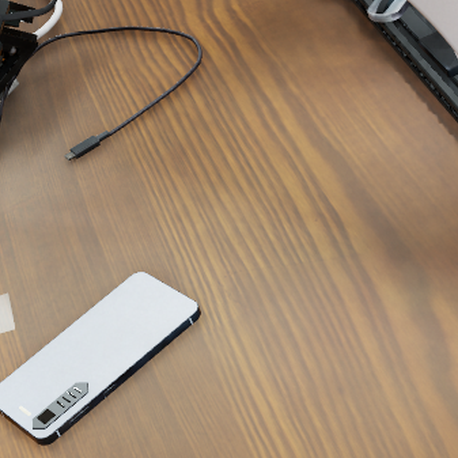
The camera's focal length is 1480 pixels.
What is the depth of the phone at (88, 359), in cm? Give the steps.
Real span ≈ 14.7 cm
Endpoints: (13, 423), (173, 288)
Span in the image = √((173 − 13)² + (423 − 288)²) = 209 px
Depth = focal length × real span ÷ span in the image = 1480 × 14.7 ÷ 209 = 104.1 cm
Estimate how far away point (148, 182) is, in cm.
114.7
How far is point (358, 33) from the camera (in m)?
1.208
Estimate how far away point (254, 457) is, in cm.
89.5
